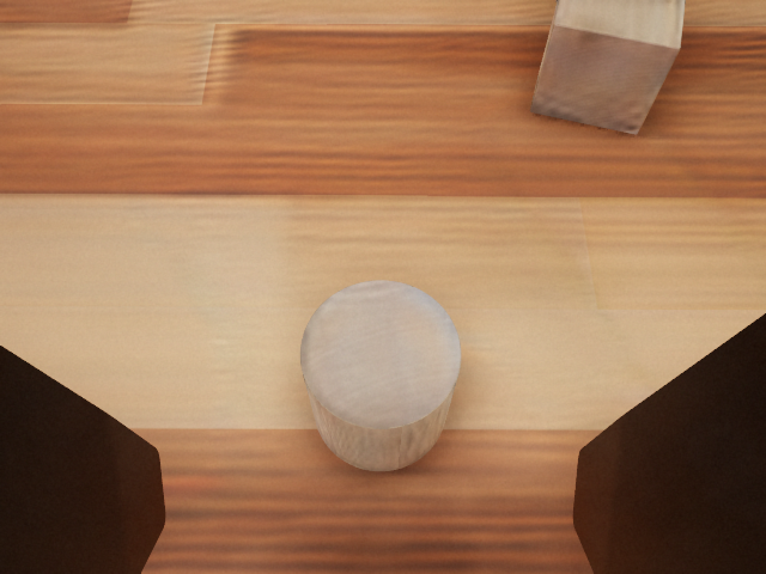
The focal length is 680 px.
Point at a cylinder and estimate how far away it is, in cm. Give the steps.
Location: (360, 344)
Edges: (307, 393), (461, 355)
Size in pixels = √((461 - 307)² + (393 - 355)²) = 159 px
Physical size ≈ 2.7 cm
Depth = focal length · physical size / size in pixels = 680 · 2.7 / 159 = 11.5 cm
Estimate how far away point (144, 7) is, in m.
0.203
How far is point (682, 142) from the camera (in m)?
0.180
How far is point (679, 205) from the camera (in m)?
0.171
